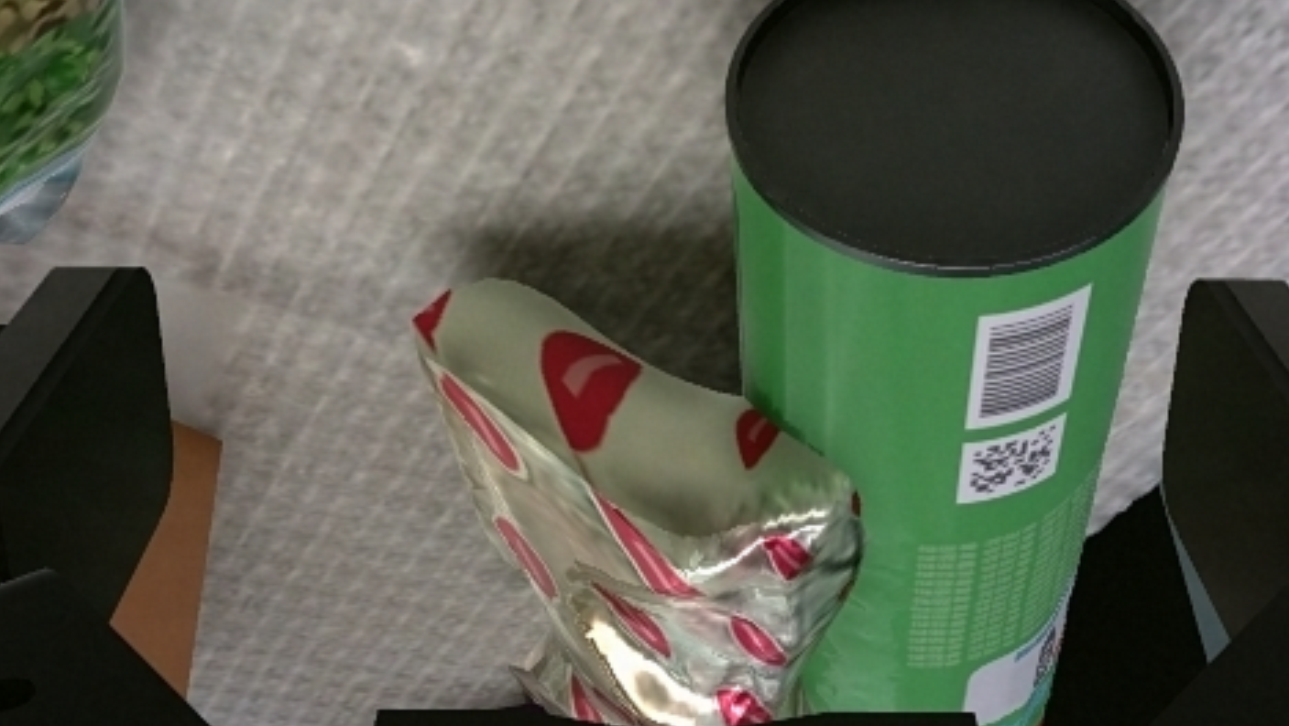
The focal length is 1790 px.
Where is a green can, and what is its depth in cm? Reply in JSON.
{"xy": [1021, 188], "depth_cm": 26.2}
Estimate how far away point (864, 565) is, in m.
0.322
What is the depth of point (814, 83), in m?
0.278
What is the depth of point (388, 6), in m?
0.295
